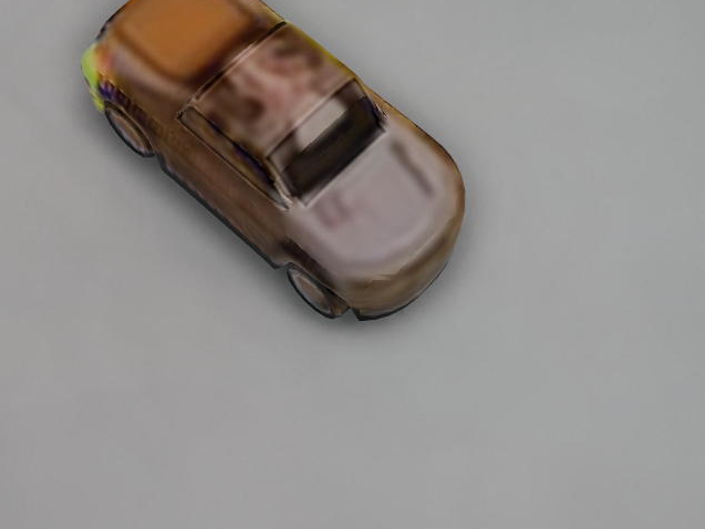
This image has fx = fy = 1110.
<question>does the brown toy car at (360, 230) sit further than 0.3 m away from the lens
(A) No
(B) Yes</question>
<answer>(A)</answer>
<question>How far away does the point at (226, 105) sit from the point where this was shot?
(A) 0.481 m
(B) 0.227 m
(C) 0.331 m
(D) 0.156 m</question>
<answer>(D)</answer>
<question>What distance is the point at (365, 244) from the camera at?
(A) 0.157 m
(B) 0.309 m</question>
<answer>(A)</answer>
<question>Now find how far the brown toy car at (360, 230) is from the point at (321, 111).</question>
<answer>0.018 m</answer>
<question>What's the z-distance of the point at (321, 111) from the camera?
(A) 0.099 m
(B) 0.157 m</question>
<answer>(B)</answer>
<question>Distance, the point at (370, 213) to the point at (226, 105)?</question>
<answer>0.025 m</answer>
